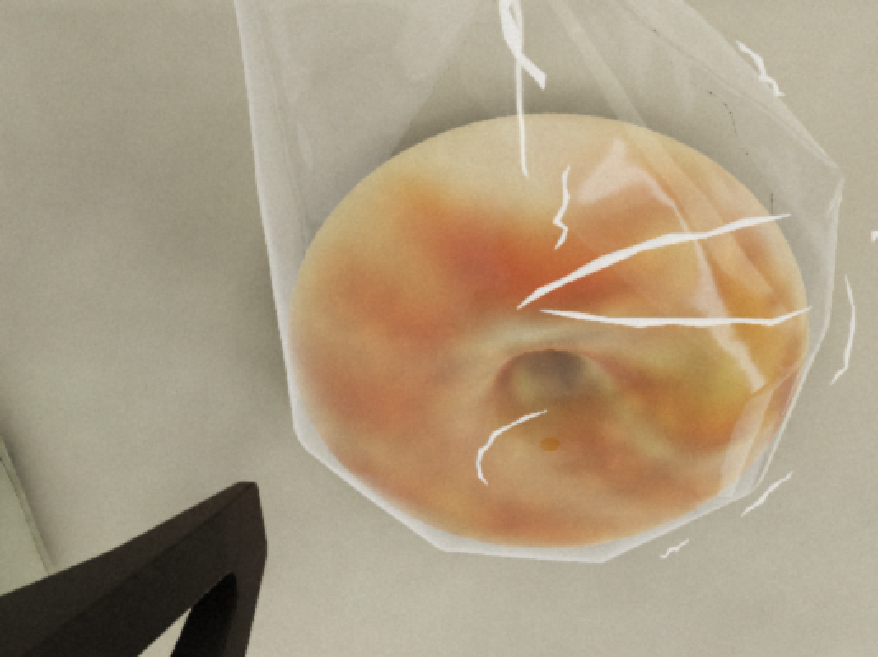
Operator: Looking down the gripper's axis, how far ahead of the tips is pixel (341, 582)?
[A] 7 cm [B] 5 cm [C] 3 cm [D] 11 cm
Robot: A
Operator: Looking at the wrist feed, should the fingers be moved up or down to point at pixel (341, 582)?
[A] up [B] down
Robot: B
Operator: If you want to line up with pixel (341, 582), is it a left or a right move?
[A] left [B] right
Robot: A
